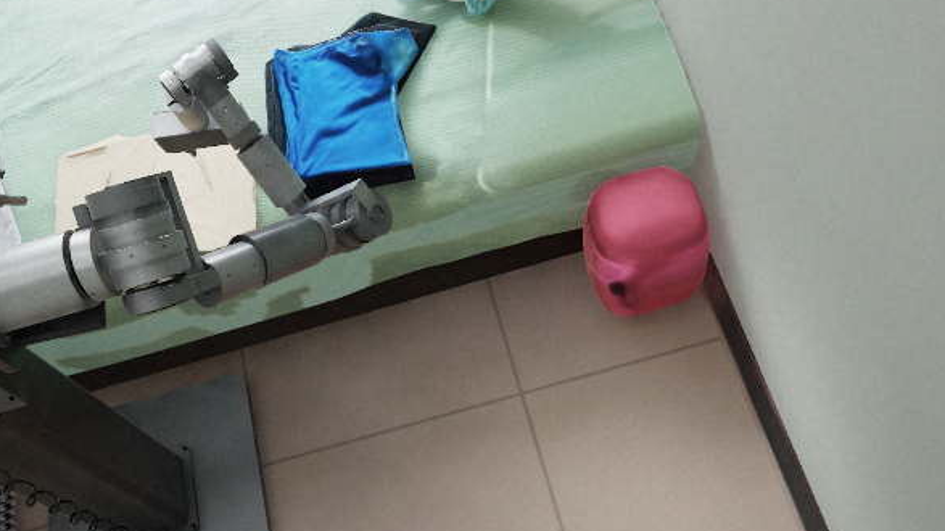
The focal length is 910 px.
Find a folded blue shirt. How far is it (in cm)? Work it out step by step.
Pixel: (321, 116)
Edges: (276, 112), (397, 99)
Size in the image = √((397 - 276)² + (112 - 99)²) = 122 px
True size ≈ 23.2 cm
Distance from the camera = focal length × true size / size in the image = 910 × 23.2 / 122 = 173.0 cm
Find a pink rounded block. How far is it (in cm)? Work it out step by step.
Pixel: (628, 224)
Edges: (584, 258), (708, 223)
Size in the image = √((708 - 584)² + (258 - 223)²) = 129 px
True size ≈ 24.8 cm
Distance from the camera = focal length × true size / size in the image = 910 × 24.8 / 129 = 174.9 cm
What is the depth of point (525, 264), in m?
2.097
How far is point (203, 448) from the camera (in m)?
2.022
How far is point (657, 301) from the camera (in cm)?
188.8
